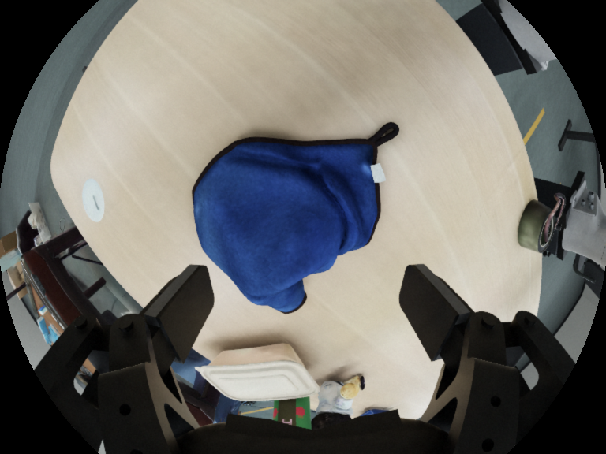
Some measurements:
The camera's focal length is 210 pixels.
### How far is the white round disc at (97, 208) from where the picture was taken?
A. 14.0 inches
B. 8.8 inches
B. 8.8 inches

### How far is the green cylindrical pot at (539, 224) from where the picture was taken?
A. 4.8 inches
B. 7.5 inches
B. 7.5 inches

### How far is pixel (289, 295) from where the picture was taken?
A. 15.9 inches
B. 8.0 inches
B. 8.0 inches

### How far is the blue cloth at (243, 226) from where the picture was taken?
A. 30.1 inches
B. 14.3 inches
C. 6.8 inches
C. 6.8 inches

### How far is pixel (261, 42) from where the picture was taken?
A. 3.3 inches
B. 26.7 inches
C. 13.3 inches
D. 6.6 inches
D. 6.6 inches

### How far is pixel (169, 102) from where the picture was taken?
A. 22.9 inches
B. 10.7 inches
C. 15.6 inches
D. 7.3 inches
D. 7.3 inches

